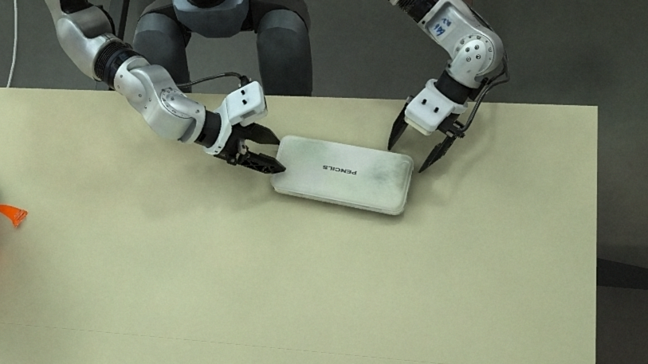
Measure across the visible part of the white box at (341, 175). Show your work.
Real span: about 9.0 cm
Opposite edges: (336, 203), (347, 145)
Span in pixels = sqrt((347 - 336)^2 + (203 - 145)^2) = 59 px
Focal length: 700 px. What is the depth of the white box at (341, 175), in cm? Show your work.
Depth = focal length * real span / span in pixels = 700 * 9.0 / 59 = 106.8 cm
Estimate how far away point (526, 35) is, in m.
1.84
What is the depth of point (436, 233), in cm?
101.7
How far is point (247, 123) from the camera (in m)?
0.96
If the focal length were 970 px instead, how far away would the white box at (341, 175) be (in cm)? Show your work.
Depth = focal length * real span / span in pixels = 970 * 9.0 / 59 = 148.0 cm
